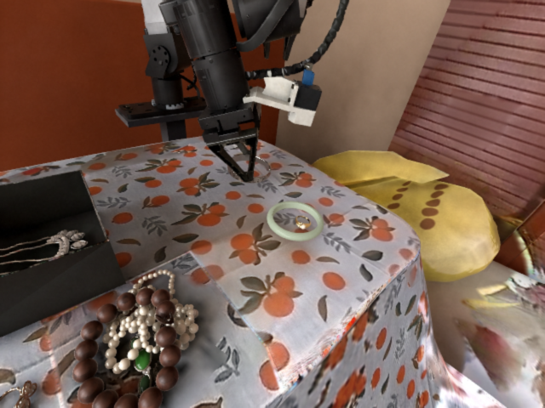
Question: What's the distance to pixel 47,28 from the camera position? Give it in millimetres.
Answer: 581

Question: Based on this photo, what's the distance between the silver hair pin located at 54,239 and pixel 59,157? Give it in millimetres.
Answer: 612

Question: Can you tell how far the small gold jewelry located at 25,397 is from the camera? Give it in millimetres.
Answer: 166

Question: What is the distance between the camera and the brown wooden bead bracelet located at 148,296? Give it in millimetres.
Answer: 211

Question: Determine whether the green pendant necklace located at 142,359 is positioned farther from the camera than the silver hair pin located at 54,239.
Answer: No.

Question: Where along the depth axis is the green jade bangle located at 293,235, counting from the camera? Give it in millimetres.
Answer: 306

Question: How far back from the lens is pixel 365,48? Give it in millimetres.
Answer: 1427

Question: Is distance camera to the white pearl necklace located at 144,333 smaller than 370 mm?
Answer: Yes.

